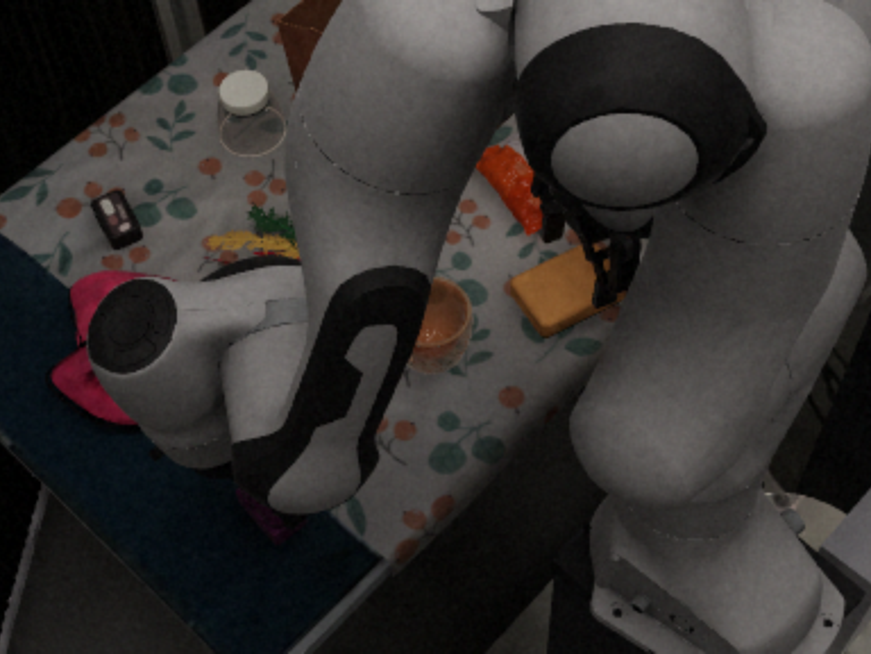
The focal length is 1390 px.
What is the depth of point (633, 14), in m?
0.623
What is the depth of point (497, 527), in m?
2.043
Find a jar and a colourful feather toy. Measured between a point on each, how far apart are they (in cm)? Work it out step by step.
Jar: pixel (266, 132), depth ≈ 149.7 cm
Colourful feather toy: pixel (280, 221), depth ≈ 143.4 cm
Offset across the image ≈ 10.2 cm
Depth offset = 149.7 − 143.4 = 6.3 cm
Straight-line distance = √(offset across the image² + depth offset²) = √(10.2² + 6.3²) = 12.0 cm
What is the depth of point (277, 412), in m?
0.909
